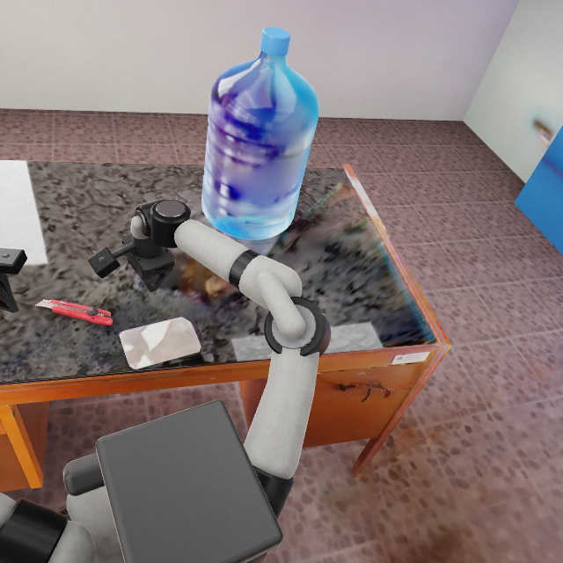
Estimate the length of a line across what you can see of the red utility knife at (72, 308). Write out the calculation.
Real span ≈ 15.5 cm
Edges: (41, 300), (111, 319)
Span in pixels = √((111 − 41)² + (319 − 300)²) = 73 px
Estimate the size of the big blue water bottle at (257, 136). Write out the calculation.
Real span ≈ 44.1 cm
Edges: (238, 238), (273, 55)
Span in pixels = √((273 − 238)² + (238 − 55)²) = 186 px
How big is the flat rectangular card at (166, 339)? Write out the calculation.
Real span ≈ 15.2 cm
Edges: (124, 351), (195, 332)
Span in pixels = √((195 − 124)² + (351 − 332)²) = 73 px
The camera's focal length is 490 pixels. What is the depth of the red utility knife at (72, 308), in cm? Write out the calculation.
Distance from the camera = focal length × real span / span in pixels = 490 × 15.5 / 73 = 104.0 cm
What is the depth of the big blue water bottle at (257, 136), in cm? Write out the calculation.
Distance from the camera = focal length × real span / span in pixels = 490 × 44.1 / 186 = 116.2 cm
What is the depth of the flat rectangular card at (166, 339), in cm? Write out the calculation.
Distance from the camera = focal length × real span / span in pixels = 490 × 15.2 / 73 = 102.0 cm
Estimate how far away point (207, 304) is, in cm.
113.8
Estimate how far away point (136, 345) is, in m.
1.025
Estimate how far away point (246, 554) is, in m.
0.353
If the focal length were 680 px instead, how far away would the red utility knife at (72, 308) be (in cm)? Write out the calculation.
Distance from the camera = focal length × real span / span in pixels = 680 × 15.5 / 73 = 144.4 cm
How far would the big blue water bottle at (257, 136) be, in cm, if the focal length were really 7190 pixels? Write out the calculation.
Distance from the camera = focal length × real span / span in pixels = 7190 × 44.1 / 186 = 1704.7 cm
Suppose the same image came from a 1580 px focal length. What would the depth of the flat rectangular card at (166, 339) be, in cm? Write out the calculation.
Distance from the camera = focal length × real span / span in pixels = 1580 × 15.2 / 73 = 329.0 cm
